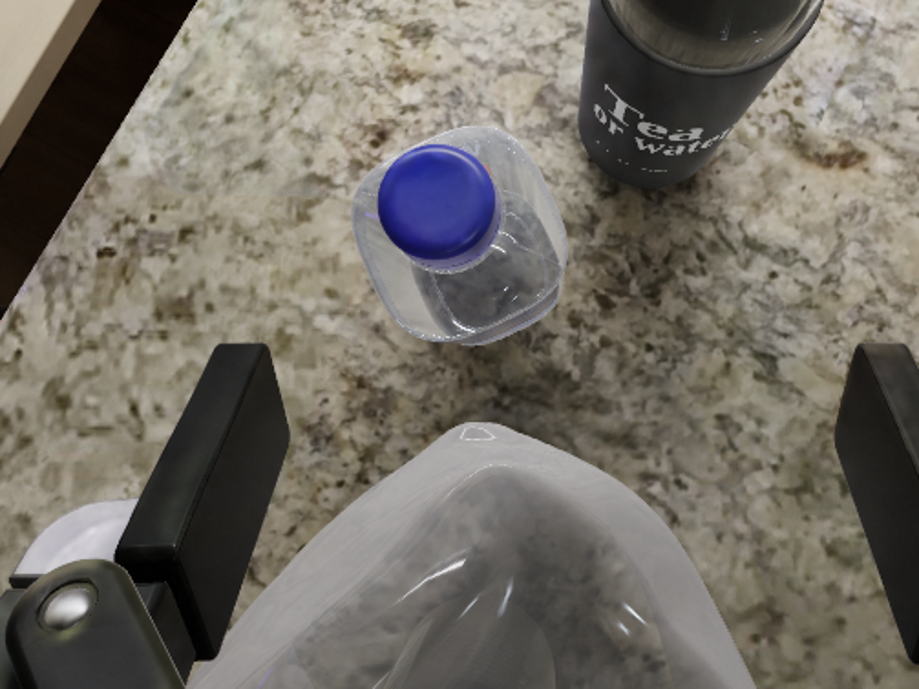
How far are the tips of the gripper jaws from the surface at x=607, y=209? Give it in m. 0.261 m
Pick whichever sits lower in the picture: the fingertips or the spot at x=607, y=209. the fingertips
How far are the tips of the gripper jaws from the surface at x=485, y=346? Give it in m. 0.253 m
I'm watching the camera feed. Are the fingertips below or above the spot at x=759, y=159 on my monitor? below
